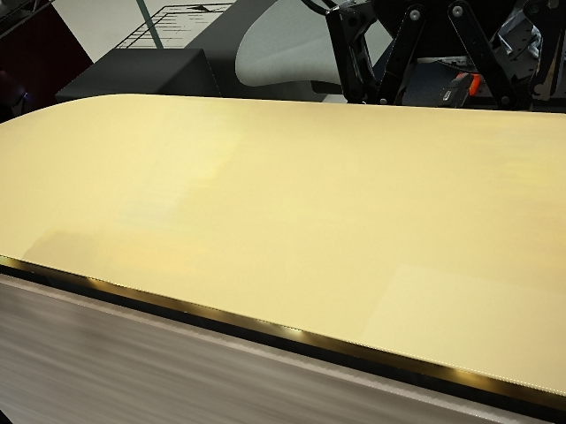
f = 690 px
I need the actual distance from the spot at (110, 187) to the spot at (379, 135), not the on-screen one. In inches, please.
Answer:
6.0 in.
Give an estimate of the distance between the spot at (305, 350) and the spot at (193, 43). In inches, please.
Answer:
81.3 in.
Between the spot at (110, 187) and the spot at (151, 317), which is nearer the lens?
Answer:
The spot at (151, 317).
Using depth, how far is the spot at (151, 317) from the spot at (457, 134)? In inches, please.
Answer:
6.6 in.
